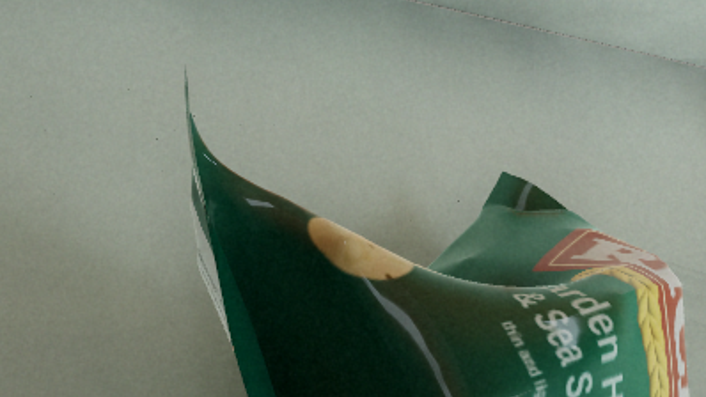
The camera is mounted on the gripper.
Find the real distance, not the image one, between point (x=281, y=325) and point (x=59, y=126). (Unit: centimeters) Number only.
=> 12.0
Please estimate how far point (x=664, y=202) lies from point (x=403, y=302). (Unit: centimeters) Number only.
=> 20.7
delta depth point (x=126, y=13) vs point (x=59, y=126)? (Unit: centimeters) Number only.
=> 3.8
Tell me how far it is between point (x=254, y=162) and point (x=125, y=172). (Unit: centimeters) Number only.
=> 3.7
For point (x=403, y=302) and point (x=125, y=172), which is farther from the camera?
=> point (x=125, y=172)
Depth estimate for point (x=664, y=202), please. (Unit: centimeters) Number only.
=> 31.9
Depth order question: does point (x=254, y=162) come after point (x=281, y=325) going away from the camera?
=> yes
